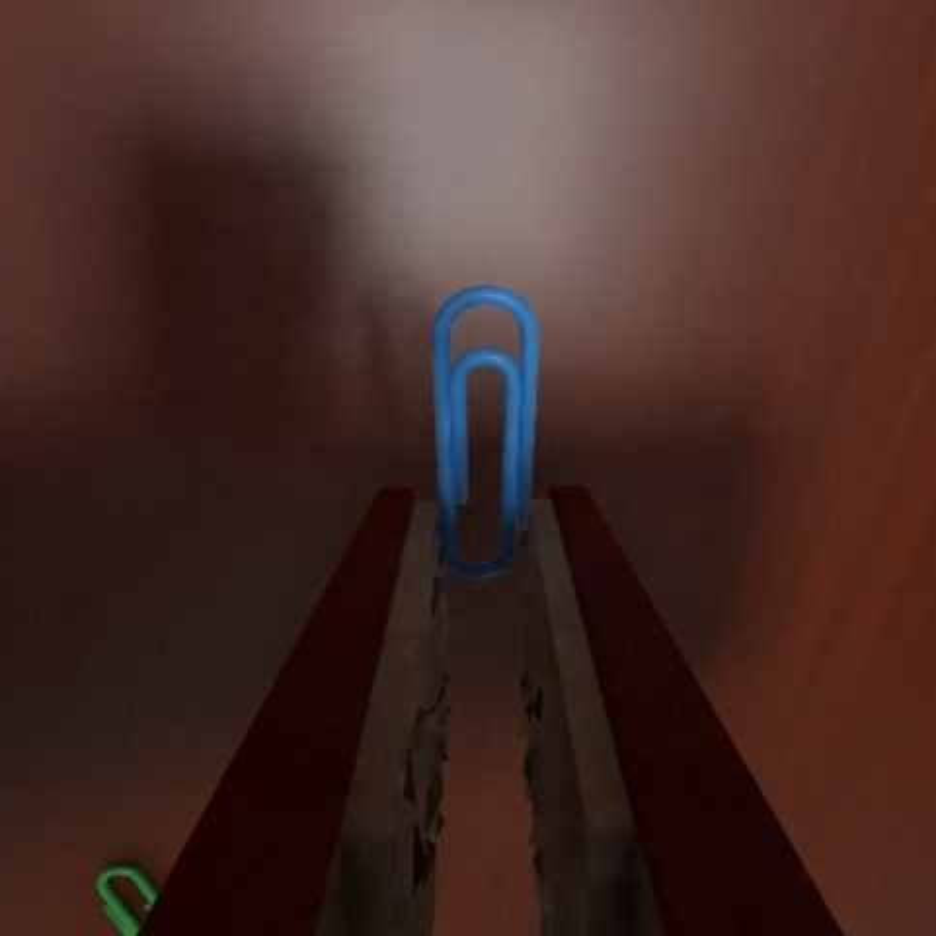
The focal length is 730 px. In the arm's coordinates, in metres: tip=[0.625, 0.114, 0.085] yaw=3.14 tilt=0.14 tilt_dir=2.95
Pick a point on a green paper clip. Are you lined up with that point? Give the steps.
Green paper clip: pixel (110, 903)
Spot straight below the gripper: (450, 481)
Offset right in the image ~ -0.055 m
Offset up in the image ~ -0.065 m
Image right, in the arm's axes = (cos(yaw), sin(yaw)) = (cos(3.14), sin(3.14)) = (-1.000, 0.002)
Image up, in the arm's axes = (-sin(yaw), cos(yaw)) = (-0.002, -1.000)
Move = offset right * image right + offset up * image up = -0.055 * (-1.000, 0.002) + (-0.065) * (-0.002, -1.000) = (0.055, 0.065) m
Target = tip + move = (0.625, 0.114) + (0.055, 0.065) = (0.680, 0.179) m
Distance to move = sqrt(0.055**2 + 0.065**2) = 0.085 m
Lined up (within 0.02 m)? 0.085 >= 0.02, so no
